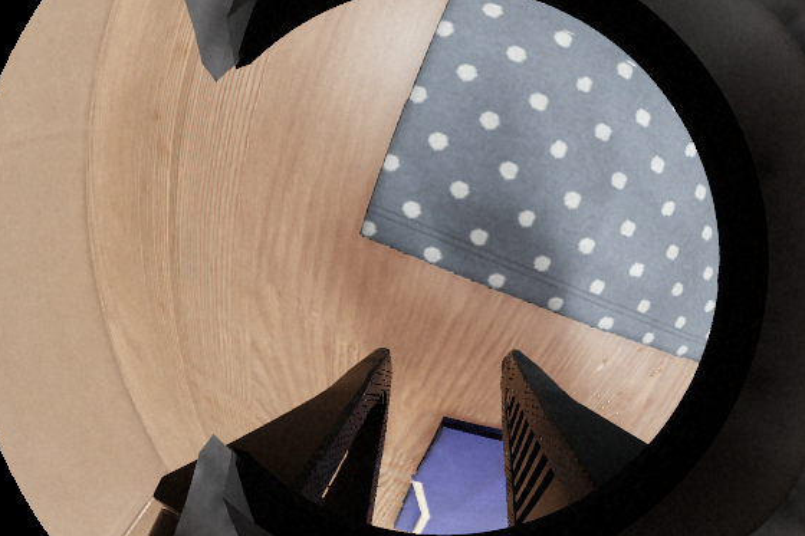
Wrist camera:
1. In the wrist cam view, is the spot at pixel (153,63) up or down from where the gripper points, and by how much?
0.146m up
2. Find the left/right offset of the spot at pixel (687,296) relative to the tips of the gripper.
0.149m to the right
3. The spot at pixel (153,63) left of the gripper? Answer yes or no.
yes
4. Tell me the sideways offset of the spot at pixel (542,194) relative to the end effector.
0.044m to the right
5. From the tips of the fingers, how far forward along the approach axis is the spot at pixel (153,63)?
0.100m
